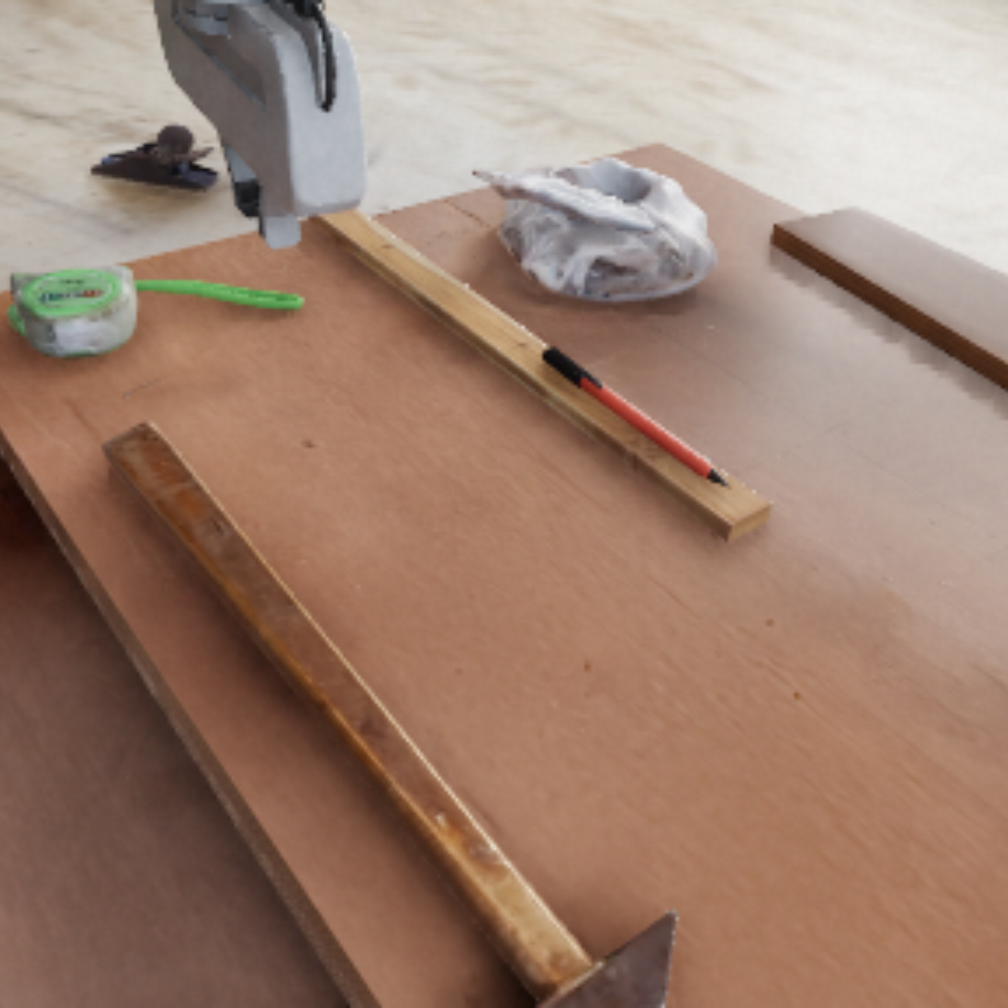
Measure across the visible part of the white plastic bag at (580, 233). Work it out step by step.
Real size ~ 16.0 cm
Edges: (504, 241), (706, 220)
Size in pixels = sqrt((706 - 504)**2 + (241 - 220)**2) = 203 px
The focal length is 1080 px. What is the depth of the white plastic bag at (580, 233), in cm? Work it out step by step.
Distance = focal length * real size / size in pixels = 1080 * 16.0 / 203 = 85.1 cm
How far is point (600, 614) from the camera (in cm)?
48.9
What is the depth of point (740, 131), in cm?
136.8
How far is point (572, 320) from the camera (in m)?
0.78
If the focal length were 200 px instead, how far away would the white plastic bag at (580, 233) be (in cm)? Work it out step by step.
Distance = focal length * real size / size in pixels = 200 * 16.0 / 203 = 15.8 cm
